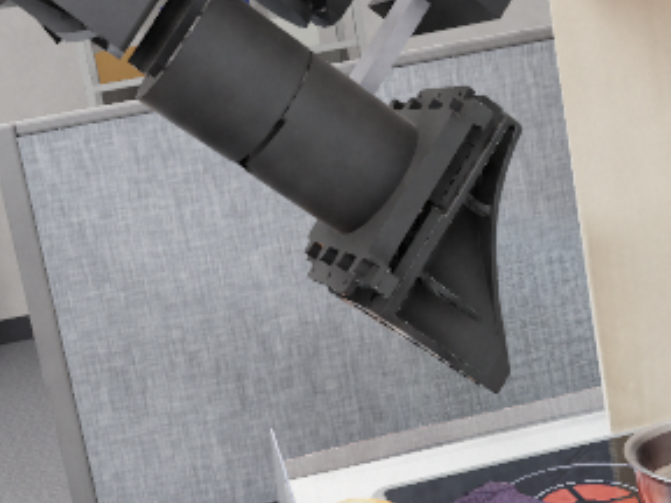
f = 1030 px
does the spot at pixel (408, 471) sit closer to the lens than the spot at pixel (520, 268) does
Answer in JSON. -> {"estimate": true}
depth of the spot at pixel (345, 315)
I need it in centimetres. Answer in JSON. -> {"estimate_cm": 73.3}
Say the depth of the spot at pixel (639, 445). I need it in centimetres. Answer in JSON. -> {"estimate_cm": 55.2}
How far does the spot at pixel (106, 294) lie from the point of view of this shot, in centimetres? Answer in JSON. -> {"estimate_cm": 70.2}
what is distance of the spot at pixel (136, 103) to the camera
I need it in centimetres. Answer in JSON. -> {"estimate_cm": 68.4}
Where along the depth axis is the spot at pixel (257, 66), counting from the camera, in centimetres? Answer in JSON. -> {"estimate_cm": 39.2}
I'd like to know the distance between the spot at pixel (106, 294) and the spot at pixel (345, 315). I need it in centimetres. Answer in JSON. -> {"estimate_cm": 16.8}
